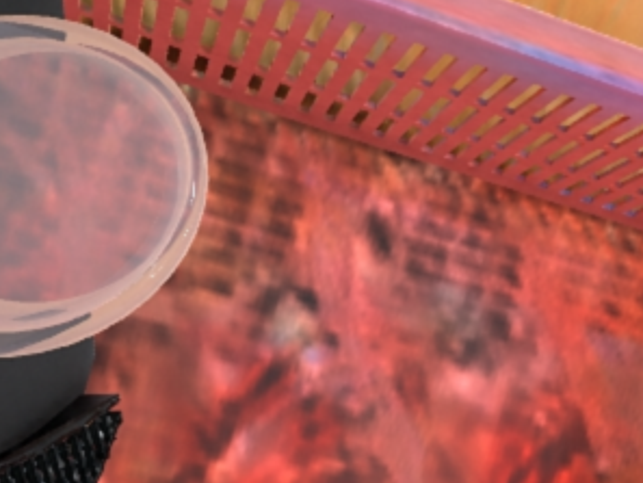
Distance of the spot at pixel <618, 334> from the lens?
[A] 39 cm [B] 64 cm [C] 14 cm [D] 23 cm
A

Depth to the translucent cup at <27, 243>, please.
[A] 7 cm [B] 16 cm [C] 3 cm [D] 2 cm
B

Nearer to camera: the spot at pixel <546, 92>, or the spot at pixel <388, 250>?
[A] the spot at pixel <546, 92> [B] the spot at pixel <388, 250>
A

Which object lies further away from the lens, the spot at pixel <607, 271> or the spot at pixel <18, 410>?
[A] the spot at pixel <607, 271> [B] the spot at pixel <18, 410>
A

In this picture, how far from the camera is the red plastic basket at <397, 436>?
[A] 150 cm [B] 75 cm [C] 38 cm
C

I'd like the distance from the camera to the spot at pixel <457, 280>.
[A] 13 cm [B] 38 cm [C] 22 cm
B

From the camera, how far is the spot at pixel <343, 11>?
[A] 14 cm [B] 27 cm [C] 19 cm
B

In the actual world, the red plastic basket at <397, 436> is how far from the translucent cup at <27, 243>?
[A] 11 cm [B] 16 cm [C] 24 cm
C

